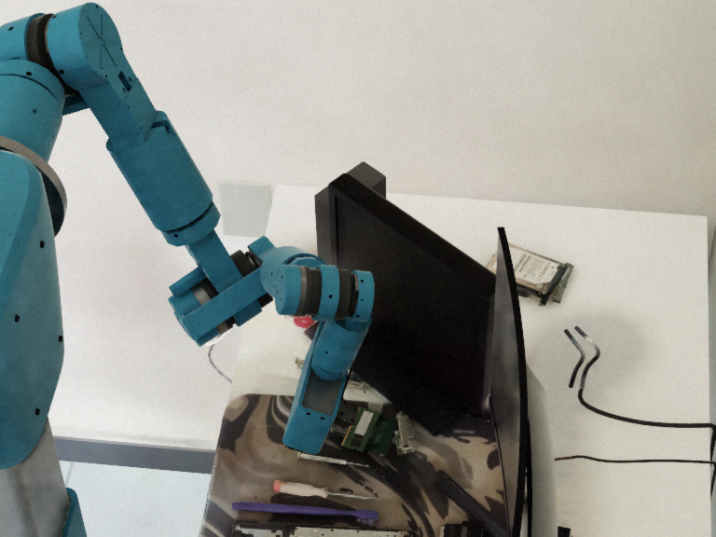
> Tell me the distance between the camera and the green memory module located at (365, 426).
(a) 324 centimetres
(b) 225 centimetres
b
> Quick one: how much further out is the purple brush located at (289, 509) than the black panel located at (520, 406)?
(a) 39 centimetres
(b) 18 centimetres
a
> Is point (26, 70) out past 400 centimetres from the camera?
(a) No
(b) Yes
a
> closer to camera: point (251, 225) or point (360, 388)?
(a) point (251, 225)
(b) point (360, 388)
b
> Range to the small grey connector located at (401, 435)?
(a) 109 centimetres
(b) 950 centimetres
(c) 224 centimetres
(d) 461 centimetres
c
